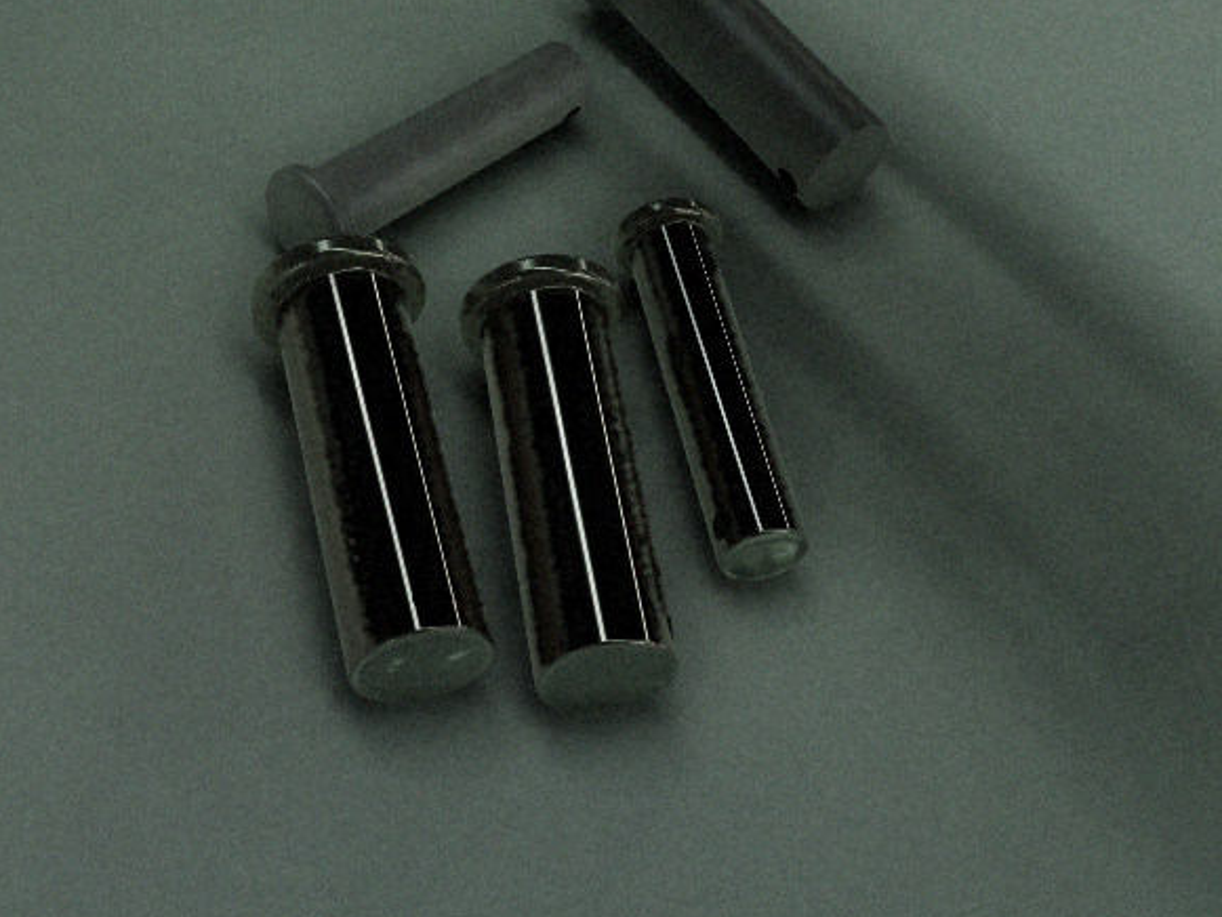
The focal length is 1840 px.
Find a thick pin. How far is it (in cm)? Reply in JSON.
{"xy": [697, 32], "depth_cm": 32.8}
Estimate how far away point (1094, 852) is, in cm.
25.2
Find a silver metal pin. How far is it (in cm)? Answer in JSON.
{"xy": [377, 539], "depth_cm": 24.2}
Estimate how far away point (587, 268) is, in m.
0.274
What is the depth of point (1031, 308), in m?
0.321
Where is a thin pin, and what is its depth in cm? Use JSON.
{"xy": [383, 175], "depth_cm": 29.5}
